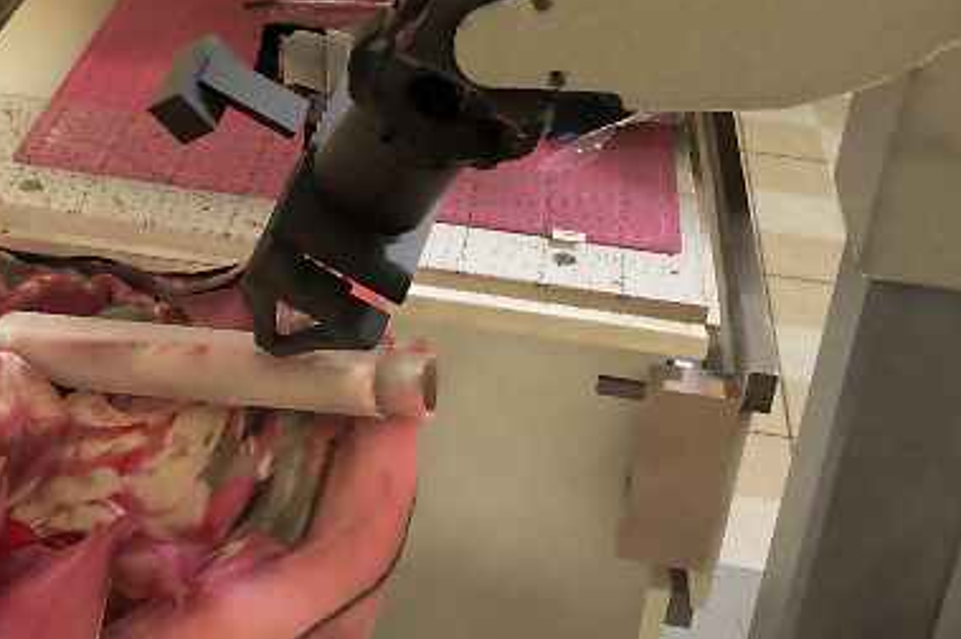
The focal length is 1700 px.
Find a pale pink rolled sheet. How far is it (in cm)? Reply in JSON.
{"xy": [166, 353], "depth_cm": 89.4}
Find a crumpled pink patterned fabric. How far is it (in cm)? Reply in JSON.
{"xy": [54, 531], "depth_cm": 82.8}
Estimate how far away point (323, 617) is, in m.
0.774
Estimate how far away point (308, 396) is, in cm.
86.3
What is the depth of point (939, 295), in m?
1.285
